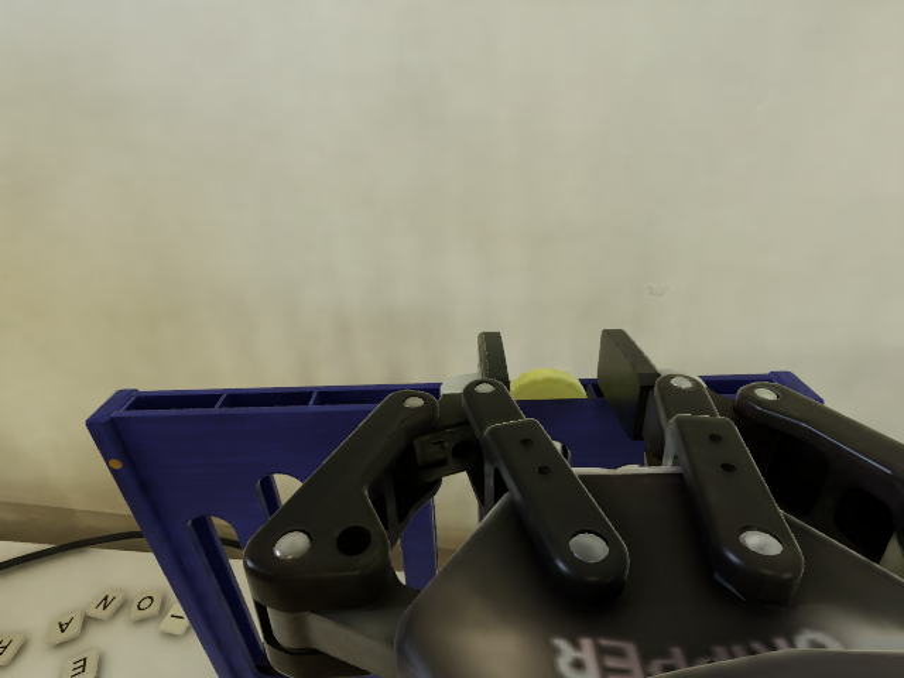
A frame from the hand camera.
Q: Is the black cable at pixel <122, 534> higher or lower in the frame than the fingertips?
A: Lower.
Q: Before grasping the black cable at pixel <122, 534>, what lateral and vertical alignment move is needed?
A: 32.4cm to the left, 25.0cm down.
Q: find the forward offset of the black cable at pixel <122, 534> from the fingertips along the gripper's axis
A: 16.2cm.
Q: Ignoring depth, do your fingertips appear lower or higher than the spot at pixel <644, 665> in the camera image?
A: Higher.
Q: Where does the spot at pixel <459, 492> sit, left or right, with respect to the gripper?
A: Left.
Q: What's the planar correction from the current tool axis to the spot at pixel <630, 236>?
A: 7.2cm to the right, 1.7cm up.
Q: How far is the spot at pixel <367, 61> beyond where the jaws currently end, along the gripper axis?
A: 14.2cm.
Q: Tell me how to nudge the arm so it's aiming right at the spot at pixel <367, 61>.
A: 8.0cm to the left, 10.9cm up.
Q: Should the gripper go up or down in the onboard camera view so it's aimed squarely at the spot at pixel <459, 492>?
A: Down.
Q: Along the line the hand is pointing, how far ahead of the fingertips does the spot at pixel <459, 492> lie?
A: 17.4cm.
